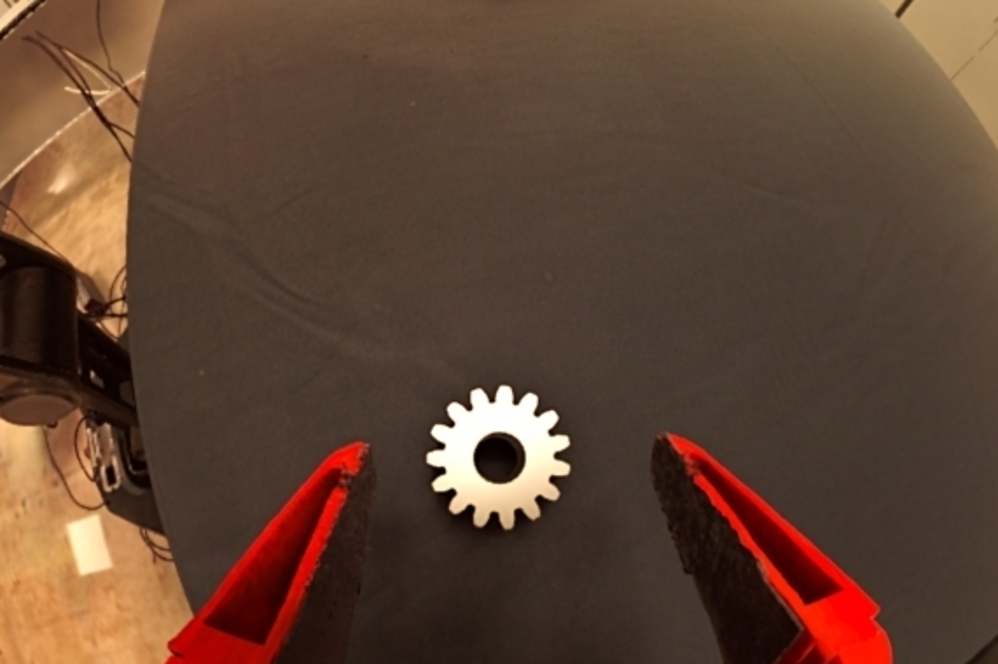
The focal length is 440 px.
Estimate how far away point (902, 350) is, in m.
0.162
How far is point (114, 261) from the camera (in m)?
1.146
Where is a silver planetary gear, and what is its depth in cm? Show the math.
Location: (479, 490)
Edges: (428, 462), (552, 454)
Apparent size = √((552 − 428)² + (462 − 454)²) = 124 px
Real size ≈ 3.6 cm
Distance from the camera = focal length × real size ÷ apparent size = 440 × 3.6 ÷ 124 = 12.8 cm
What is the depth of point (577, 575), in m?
0.142
